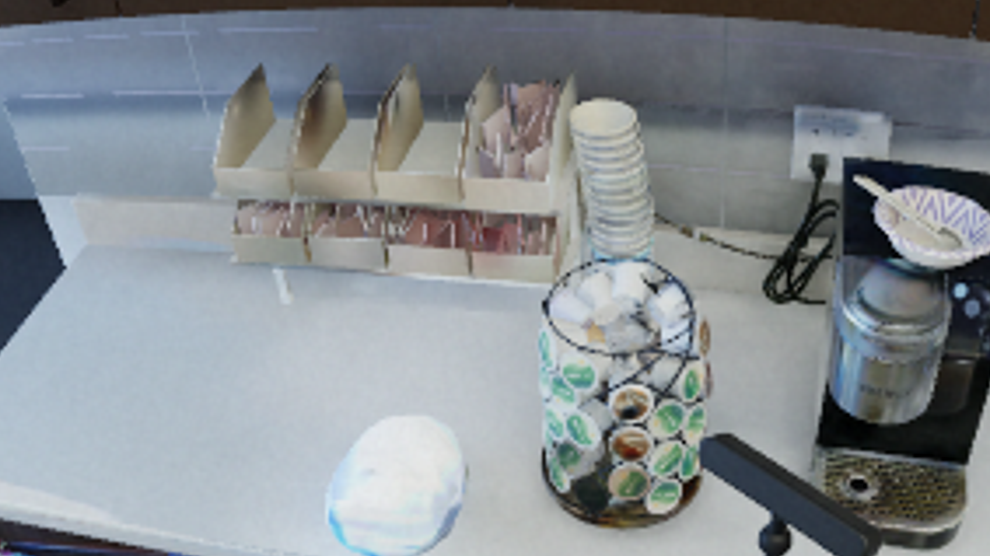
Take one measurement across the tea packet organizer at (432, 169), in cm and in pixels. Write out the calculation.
True span: about 27.2 cm
Edge pixels: (395, 77), (402, 275)
Span in the image = sqrt((402 - 395)^2 + (275 - 77)^2) = 198 px
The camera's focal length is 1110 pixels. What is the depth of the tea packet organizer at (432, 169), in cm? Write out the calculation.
Depth = focal length * true span / span in the image = 1110 * 27.2 / 198 = 152.5 cm
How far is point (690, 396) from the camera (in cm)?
122.0
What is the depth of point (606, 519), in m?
1.34
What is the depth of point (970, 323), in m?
1.15
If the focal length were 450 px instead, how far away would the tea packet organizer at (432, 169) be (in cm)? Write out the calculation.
Depth = focal length * true span / span in the image = 450 * 27.2 / 198 = 61.8 cm
